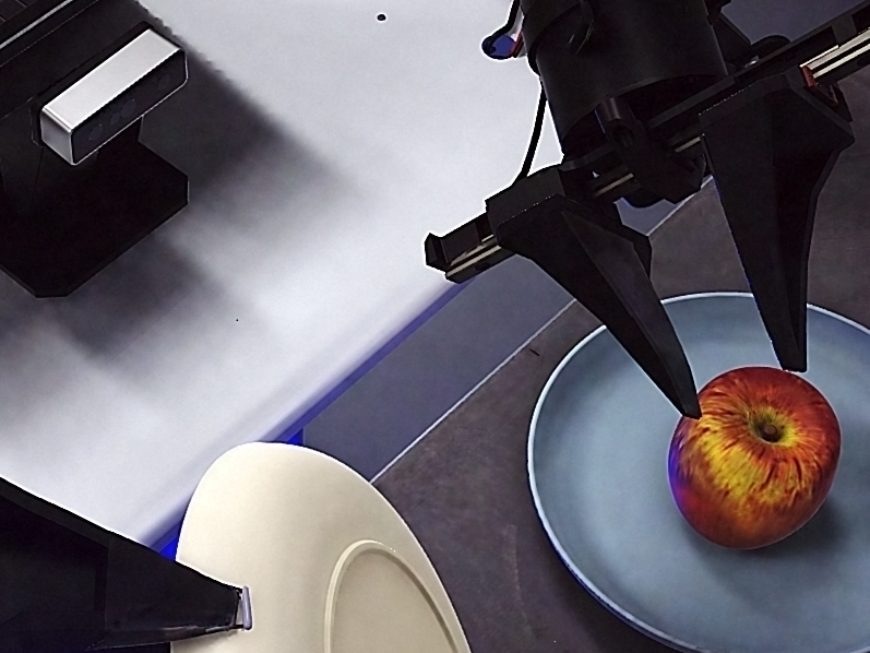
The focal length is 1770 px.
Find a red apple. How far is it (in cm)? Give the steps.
Location: (728, 465)
Endpoints: (711, 541), (794, 374)
Span in pixels = √((794 − 711)² + (541 − 374)²) = 186 px
Physical span ≈ 7.9 cm
Depth = focal length × physical span / span in pixels = 1770 × 7.9 / 186 = 75.2 cm
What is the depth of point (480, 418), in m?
0.818
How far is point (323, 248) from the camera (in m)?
0.879
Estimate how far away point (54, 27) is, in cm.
95.9
